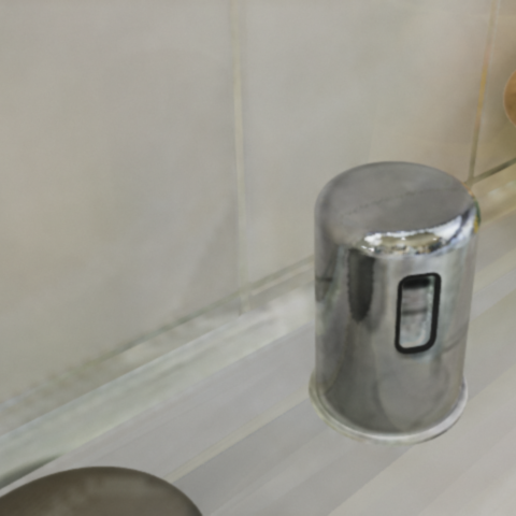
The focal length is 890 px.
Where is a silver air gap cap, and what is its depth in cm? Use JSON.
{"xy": [382, 388], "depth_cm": 23.2}
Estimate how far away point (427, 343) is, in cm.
22.7
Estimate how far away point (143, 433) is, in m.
0.241
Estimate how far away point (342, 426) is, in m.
0.245
